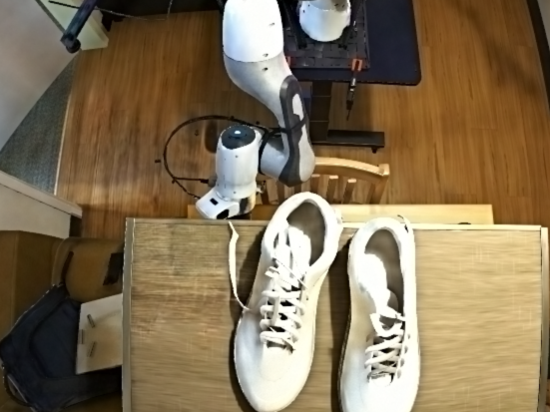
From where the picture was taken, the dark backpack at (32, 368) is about 1.18 metres away.
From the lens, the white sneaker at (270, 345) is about 0.55 metres away.
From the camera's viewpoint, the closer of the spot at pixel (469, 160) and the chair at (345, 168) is the chair at (345, 168).
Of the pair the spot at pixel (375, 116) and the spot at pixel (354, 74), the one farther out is the spot at pixel (375, 116).
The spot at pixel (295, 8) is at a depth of 1.33 metres.
